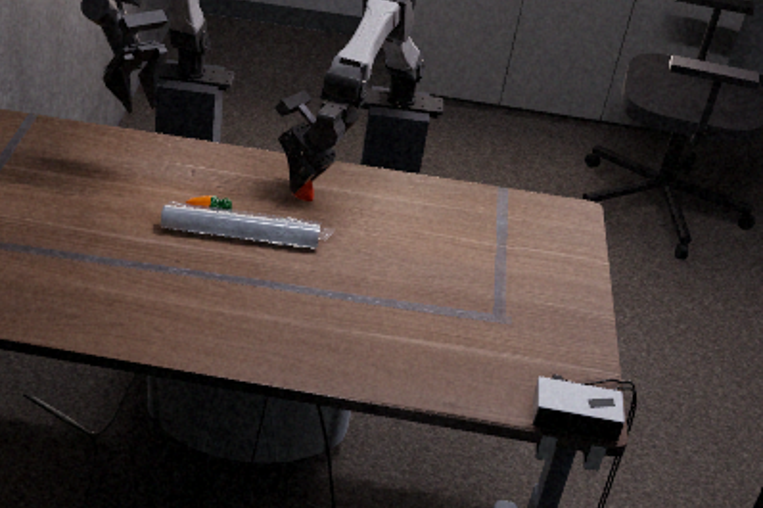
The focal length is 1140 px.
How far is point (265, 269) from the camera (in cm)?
212.6
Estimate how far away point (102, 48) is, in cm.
391.1
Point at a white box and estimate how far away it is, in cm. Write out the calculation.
Location: (578, 416)
Edges: (581, 435), (586, 383)
Apparent span = √((586 - 581)² + (435 - 383)²) = 52 px
Real span ≈ 8.8 cm
Depth = focal length × real span / apparent span = 1140 × 8.8 / 52 = 192.9 cm
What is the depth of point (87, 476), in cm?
289.8
